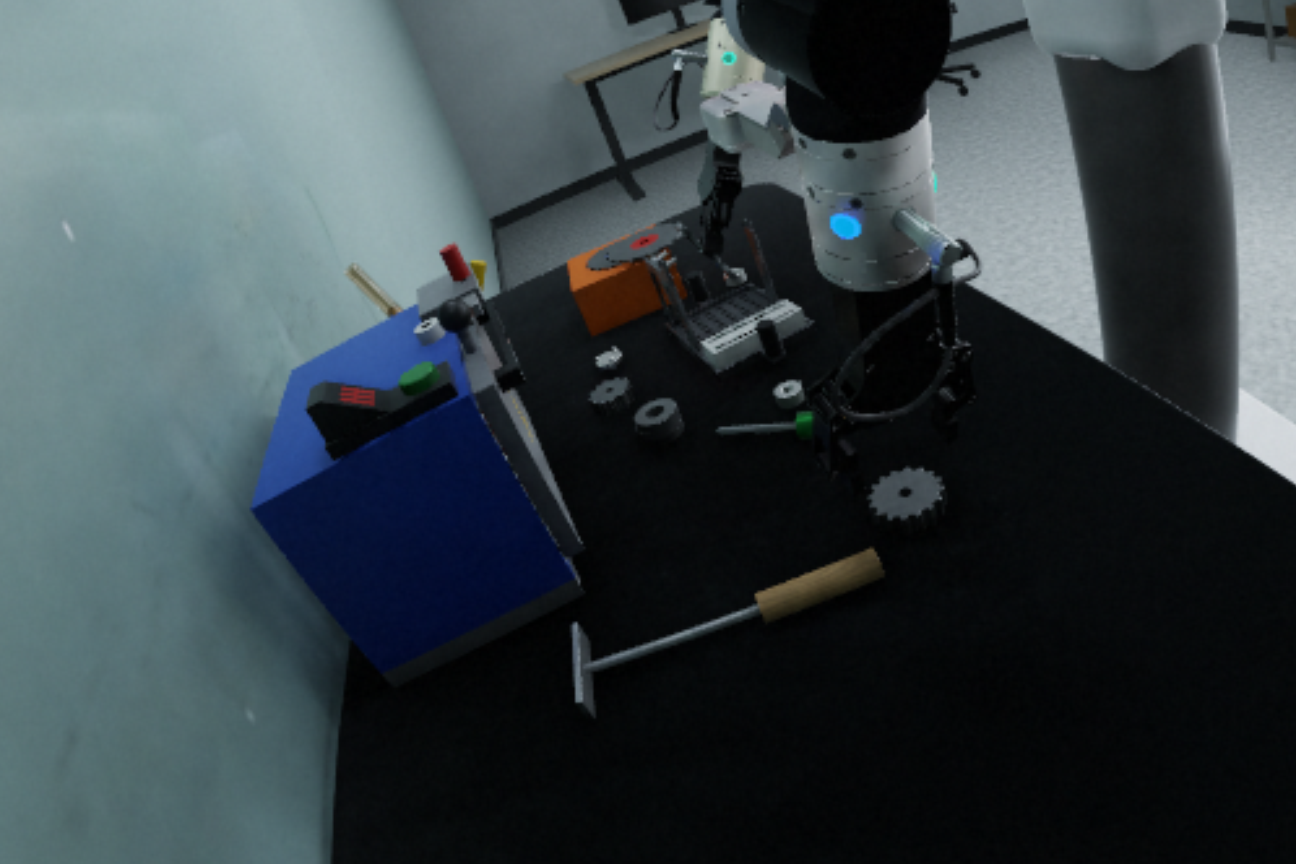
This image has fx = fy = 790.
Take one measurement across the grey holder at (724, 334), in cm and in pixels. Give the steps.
Physical span ~ 11.7 cm
Edge pixels: (671, 335), (770, 274)
Span in the image = sqrt((770 - 671)**2 + (335 - 274)**2) = 116 px
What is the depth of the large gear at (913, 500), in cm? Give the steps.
Physical span ~ 4.6 cm
Edge pixels: (869, 509), (944, 494)
Span in the image = sqrt((944 - 869)**2 + (509 - 494)**2) = 76 px
Distance from the camera = focal length * physical span / span in the image = 790 * 4.6 / 76 = 47.8 cm
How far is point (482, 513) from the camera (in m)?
0.46
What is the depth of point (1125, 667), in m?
0.32
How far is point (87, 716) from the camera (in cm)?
25.3
